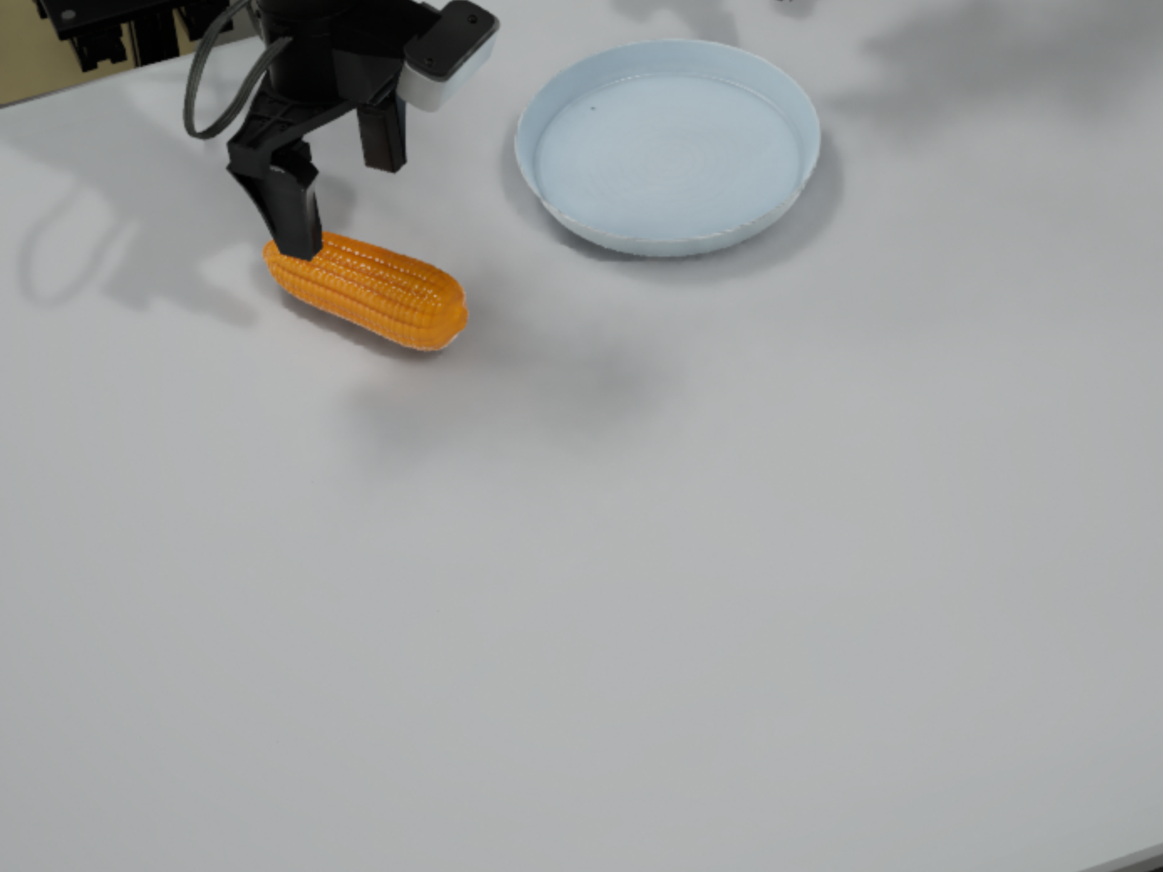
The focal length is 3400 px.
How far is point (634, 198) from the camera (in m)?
1.97
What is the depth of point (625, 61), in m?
2.04
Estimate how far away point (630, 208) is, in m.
1.97
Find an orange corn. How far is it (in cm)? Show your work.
Position in the image: (428, 309)
Opposite edges: (350, 320), (381, 246)
Span in the image = √((381 − 350)² + (320 − 246)²) = 80 px
Physical span ≈ 4.5 cm
Depth = focal length × physical span / span in the image = 3400 × 4.5 / 80 = 191.2 cm
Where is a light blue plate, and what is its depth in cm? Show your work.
Position in the image: (726, 124)
Opposite edges: (514, 147), (820, 147)
Span in the image = 820 − 514 = 306 px
Physical span ≈ 17.9 cm
Depth = focal length × physical span / span in the image = 3400 × 17.9 / 306 = 198.9 cm
